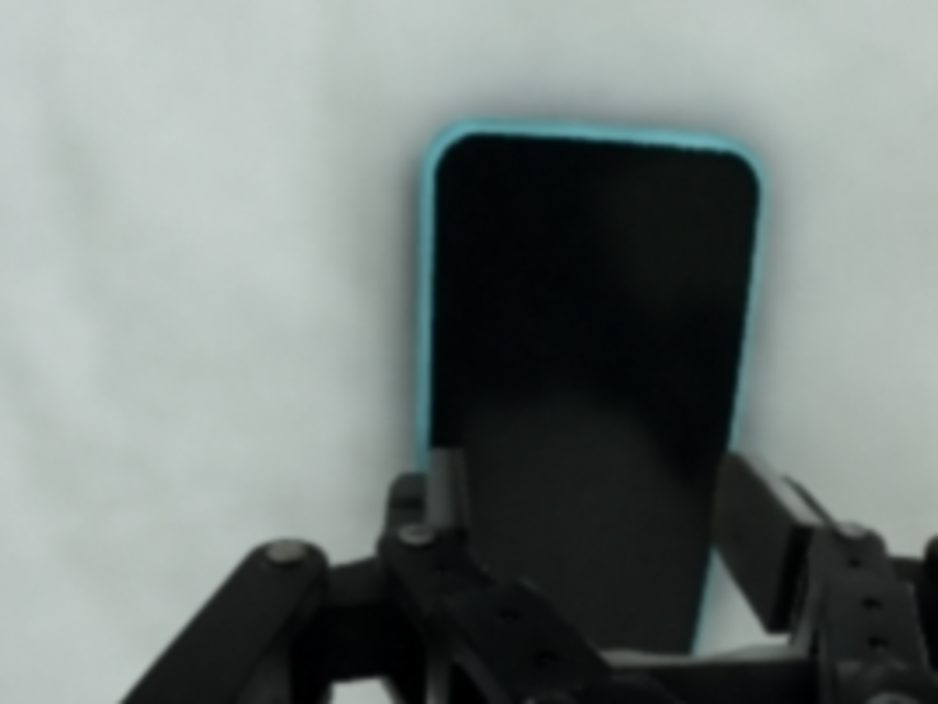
- Ignoring left-right and up-down, how far ahead of the fingers along the tool axis is the spot at (x=512, y=246)? Tell me briefly.
- About 9 millimeters.
- Ignoring left-right and up-down, how far ahead of the fingers along the tool axis is the spot at (x=36, y=576)? Tell me briefly.
- About 21 millimeters.
- Ignoring left-right and up-down, how far ahead of the fingers along the tool axis is the spot at (x=582, y=548)? Tell me briefly.
- About 11 millimeters.
- which way to nudge the arm for the spot at (x=512, y=246), left or right
Tell me briefly.
- Easy: left.
- sideways move needed to align with the spot at (x=36, y=576)? Tell me briefly.
- Around 134 millimeters left.
